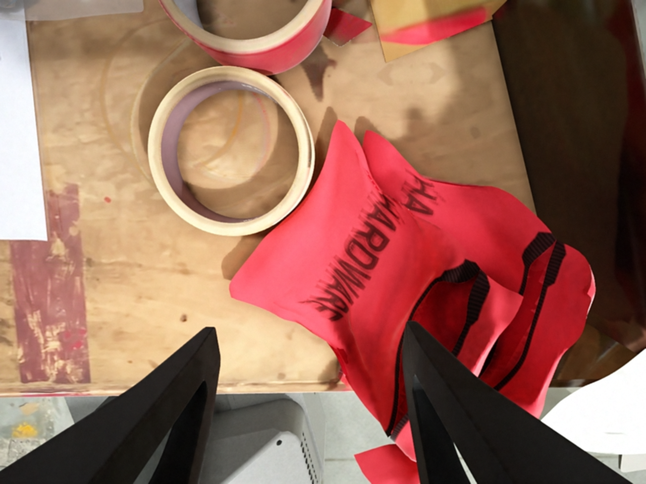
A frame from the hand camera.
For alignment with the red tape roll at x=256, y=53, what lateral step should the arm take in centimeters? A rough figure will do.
left: 3 cm

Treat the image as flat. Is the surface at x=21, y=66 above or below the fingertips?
above

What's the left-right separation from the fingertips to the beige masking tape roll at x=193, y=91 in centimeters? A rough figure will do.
left: 7 cm

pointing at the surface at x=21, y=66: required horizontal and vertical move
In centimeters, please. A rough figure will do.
left: 18 cm / up: 5 cm

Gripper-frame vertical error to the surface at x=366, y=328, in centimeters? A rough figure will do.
down: 8 cm

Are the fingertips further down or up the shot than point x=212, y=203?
down

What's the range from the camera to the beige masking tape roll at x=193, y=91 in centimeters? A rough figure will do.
about 23 cm

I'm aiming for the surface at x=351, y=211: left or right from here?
right

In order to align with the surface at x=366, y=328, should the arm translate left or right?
right

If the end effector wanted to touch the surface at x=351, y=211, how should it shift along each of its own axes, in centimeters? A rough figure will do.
right: 2 cm / down: 2 cm / forward: 13 cm

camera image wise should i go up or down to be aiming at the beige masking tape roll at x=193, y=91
up

